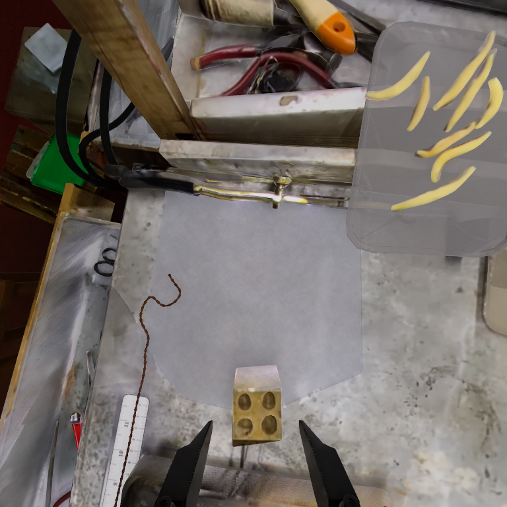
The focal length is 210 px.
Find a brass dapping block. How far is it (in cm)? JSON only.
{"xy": [255, 422], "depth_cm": 15.9}
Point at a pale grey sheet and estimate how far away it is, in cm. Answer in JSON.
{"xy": [308, 321], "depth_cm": 19.9}
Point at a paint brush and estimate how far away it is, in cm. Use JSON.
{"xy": [314, 16], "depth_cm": 19.4}
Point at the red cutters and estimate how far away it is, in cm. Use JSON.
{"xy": [271, 59], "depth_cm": 19.9}
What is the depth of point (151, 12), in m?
0.446
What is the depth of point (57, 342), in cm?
39.7
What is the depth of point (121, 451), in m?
0.190
